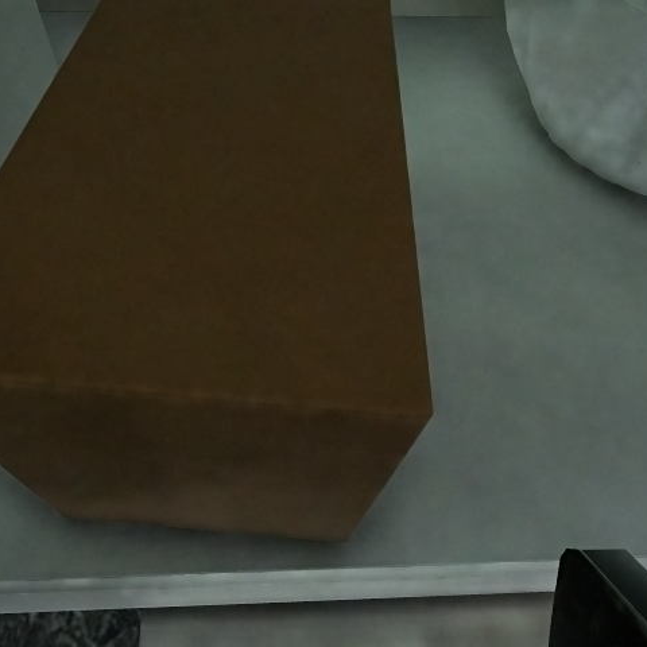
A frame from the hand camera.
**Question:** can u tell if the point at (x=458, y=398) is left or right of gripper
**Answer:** right

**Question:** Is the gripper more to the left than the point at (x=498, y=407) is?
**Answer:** yep

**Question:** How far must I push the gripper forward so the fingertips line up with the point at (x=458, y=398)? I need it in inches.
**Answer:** 3.2 inches

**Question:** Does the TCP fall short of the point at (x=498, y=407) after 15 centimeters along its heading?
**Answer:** nope

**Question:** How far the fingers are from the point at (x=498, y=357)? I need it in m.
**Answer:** 0.124 meters

